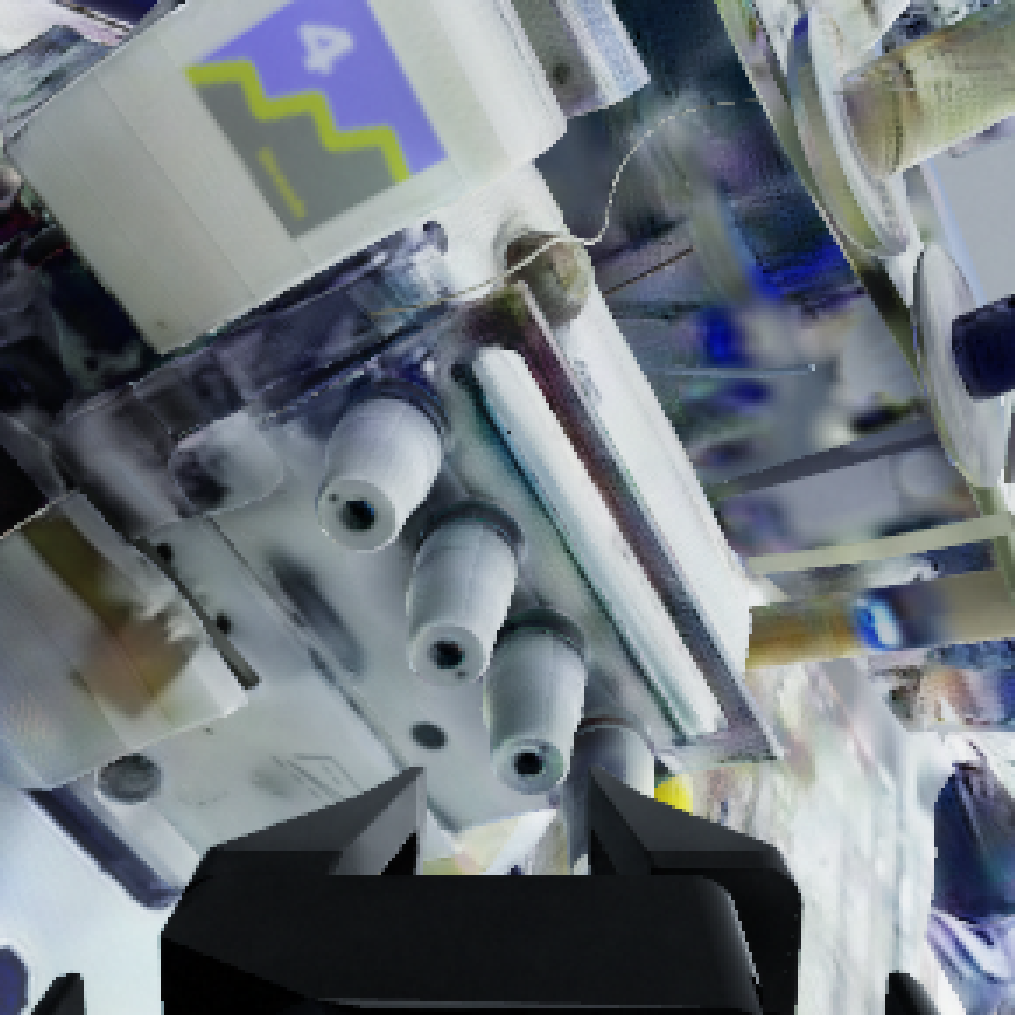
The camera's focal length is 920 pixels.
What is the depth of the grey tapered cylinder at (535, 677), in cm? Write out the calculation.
Actual size ≈ 4.4 cm
Edges: (516, 790), (547, 609)
Size in the image = √((547 − 516)² + (790 − 609)²) = 184 px
Distance from the camera = focal length × actual size ÷ size in the image = 920 × 4.4 ÷ 184 = 22.0 cm
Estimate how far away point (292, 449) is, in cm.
21.6
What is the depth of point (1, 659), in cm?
24.0
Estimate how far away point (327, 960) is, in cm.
10.8
